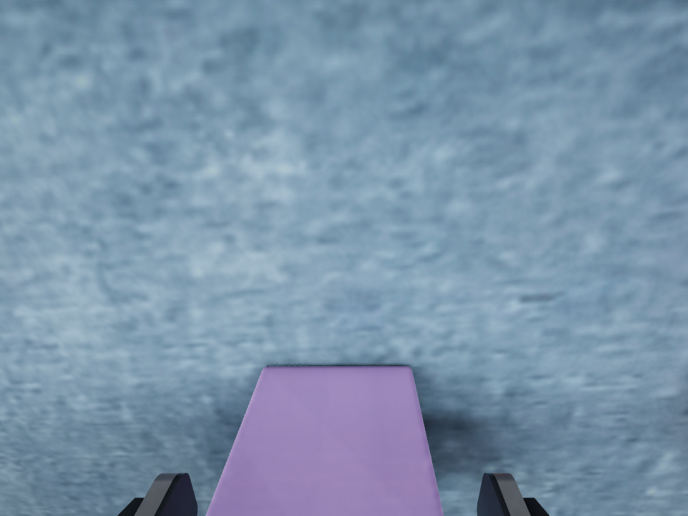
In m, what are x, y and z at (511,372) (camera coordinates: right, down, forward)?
(0.057, 0.039, 0.111)

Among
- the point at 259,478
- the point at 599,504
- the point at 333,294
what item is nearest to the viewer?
the point at 259,478

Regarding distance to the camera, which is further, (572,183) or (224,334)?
(224,334)

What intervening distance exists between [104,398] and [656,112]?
188mm

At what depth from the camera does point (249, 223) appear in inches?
3.74

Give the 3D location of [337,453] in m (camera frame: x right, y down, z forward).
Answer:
(-0.001, 0.048, 0.082)

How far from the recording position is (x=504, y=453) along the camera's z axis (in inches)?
4.92

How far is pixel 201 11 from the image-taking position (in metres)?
0.077

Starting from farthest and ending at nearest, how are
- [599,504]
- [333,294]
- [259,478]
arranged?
1. [599,504]
2. [333,294]
3. [259,478]

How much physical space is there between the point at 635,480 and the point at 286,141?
182mm

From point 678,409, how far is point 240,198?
0.543ft

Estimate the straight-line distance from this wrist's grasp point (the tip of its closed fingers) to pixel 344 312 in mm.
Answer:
50

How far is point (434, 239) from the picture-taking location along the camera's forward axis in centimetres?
9.4

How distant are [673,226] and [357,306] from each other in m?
0.093

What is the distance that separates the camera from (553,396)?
114 millimetres

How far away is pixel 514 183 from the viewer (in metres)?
0.087

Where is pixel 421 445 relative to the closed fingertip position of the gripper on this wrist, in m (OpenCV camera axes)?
(0.021, -0.020, -0.022)

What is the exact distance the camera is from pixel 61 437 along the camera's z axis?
0.130 meters

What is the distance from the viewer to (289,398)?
0.323 ft

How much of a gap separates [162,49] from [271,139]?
3.1cm

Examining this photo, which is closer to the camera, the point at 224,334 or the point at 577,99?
the point at 577,99

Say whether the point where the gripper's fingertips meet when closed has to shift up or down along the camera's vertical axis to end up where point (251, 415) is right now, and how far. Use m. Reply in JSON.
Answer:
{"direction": "up", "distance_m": 0.024}

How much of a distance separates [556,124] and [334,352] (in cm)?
9.1

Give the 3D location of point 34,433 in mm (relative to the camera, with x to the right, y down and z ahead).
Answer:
(-115, 65, 129)

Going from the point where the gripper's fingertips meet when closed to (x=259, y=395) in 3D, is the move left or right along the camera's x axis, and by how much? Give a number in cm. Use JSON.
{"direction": "left", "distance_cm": 2.3}

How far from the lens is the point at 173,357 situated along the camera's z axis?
114 mm

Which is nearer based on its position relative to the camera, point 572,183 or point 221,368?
point 572,183
